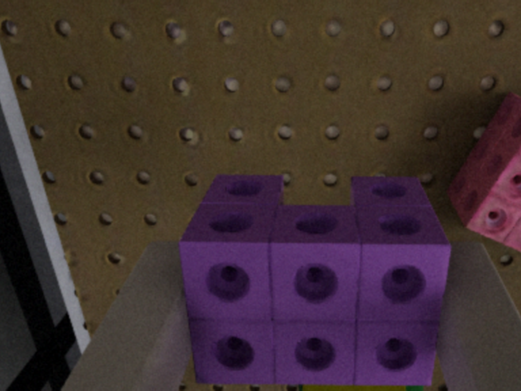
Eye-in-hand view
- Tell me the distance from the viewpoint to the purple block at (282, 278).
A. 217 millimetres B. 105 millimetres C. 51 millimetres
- B
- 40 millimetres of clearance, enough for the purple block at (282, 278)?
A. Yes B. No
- B
